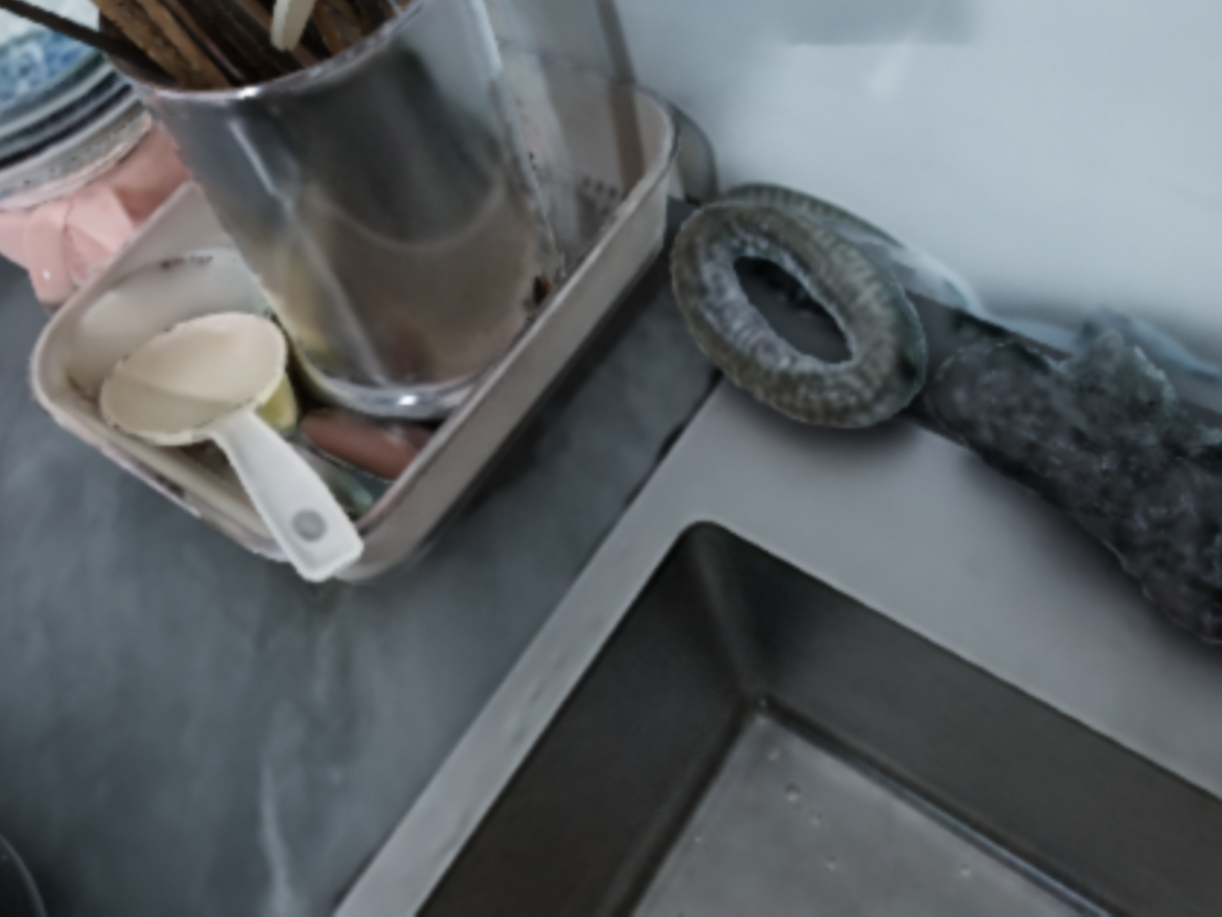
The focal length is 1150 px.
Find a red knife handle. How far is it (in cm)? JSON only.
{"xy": [356, 452], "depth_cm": 46.1}
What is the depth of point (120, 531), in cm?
48.2
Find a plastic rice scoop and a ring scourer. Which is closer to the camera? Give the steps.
Plastic rice scoop: pixel (193, 356), depth ≈ 50.3 cm
Ring scourer: pixel (897, 353), depth ≈ 41.9 cm
Depths: 41.9 < 50.3
Answer: ring scourer
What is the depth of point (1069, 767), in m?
0.40
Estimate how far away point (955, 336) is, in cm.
45.1
